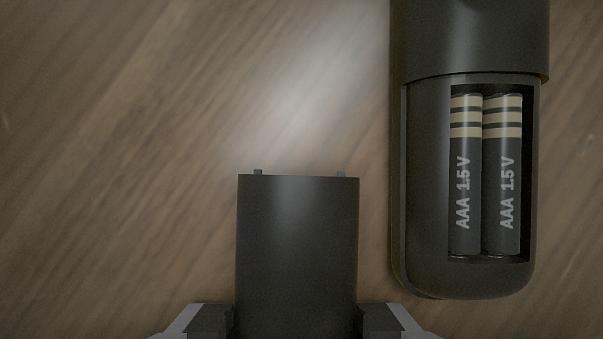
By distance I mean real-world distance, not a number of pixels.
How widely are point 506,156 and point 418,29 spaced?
1.66 inches

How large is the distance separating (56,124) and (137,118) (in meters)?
0.027

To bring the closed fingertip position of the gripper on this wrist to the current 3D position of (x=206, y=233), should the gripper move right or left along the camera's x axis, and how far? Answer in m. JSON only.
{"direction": "left", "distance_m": 0.030}

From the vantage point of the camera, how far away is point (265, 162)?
7.9cm

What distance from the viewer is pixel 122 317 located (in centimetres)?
7.9

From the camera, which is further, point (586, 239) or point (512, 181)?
point (586, 239)

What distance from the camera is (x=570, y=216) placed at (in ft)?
0.267

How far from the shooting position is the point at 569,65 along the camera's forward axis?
0.081 meters

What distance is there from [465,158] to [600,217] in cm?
6.8

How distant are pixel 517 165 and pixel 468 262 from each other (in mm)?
29

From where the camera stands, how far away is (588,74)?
81mm

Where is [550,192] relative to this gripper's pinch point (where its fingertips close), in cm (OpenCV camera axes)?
(8.9, -4.4, 0.2)

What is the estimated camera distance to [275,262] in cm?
6.7

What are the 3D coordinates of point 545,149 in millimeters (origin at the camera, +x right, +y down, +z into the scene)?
(85, -7, 81)

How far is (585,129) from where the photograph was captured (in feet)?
0.266

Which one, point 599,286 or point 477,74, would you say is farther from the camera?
point 599,286

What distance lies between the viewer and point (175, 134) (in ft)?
0.256

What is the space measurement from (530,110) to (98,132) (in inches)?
5.16

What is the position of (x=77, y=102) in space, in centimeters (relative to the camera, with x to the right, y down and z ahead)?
(-7.5, -2.2, 7.7)

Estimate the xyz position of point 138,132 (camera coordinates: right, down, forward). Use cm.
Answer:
(-5.5, -1.3, 7.8)

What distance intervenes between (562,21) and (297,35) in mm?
92

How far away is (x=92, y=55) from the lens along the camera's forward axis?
0.077 m

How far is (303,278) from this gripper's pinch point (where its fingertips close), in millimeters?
24
